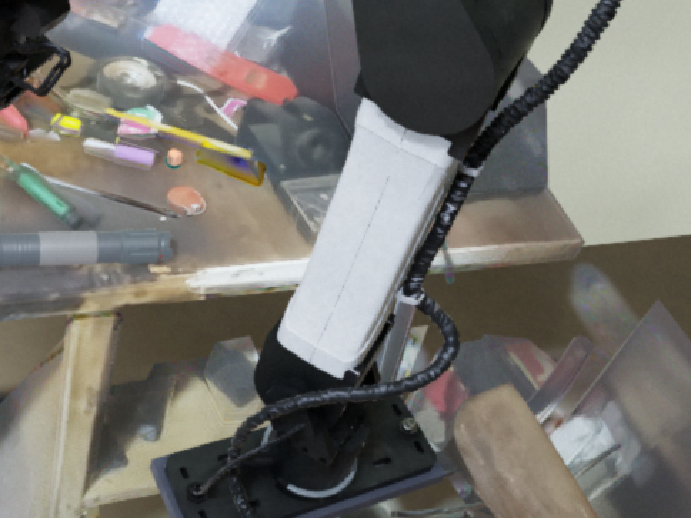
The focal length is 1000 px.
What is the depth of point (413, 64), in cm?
44.0
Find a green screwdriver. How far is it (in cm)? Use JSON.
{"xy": [47, 191], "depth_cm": 86.8}
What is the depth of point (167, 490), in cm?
69.7
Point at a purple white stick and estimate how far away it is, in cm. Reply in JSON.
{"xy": [103, 150], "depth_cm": 92.8}
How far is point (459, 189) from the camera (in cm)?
51.8
